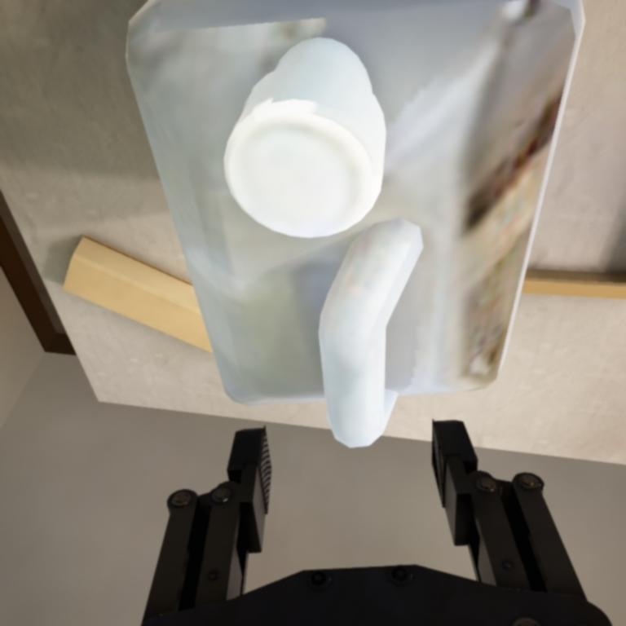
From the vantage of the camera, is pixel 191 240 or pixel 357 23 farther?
pixel 191 240

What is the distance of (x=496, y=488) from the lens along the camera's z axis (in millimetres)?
146

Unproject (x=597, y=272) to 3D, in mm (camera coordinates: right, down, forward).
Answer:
(211, -30, 447)

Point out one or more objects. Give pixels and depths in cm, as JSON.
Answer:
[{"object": "pale yellow block", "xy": [116, 271], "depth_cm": 49.2}]

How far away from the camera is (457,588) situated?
0.118m

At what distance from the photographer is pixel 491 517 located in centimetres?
13.8

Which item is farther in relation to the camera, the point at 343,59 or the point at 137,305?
the point at 137,305

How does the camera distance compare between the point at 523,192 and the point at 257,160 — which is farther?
the point at 523,192

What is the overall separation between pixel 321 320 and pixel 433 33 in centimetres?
8.7

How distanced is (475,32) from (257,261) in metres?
0.093

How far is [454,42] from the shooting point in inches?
6.02

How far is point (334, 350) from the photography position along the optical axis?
0.621ft

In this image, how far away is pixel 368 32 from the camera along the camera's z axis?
0.156m

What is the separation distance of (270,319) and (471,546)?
10.5cm

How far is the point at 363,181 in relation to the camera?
0.450 feet

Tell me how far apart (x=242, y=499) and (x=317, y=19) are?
0.124 m

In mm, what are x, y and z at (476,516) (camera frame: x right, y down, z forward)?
(38, 47, 140)

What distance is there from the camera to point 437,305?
0.665 ft
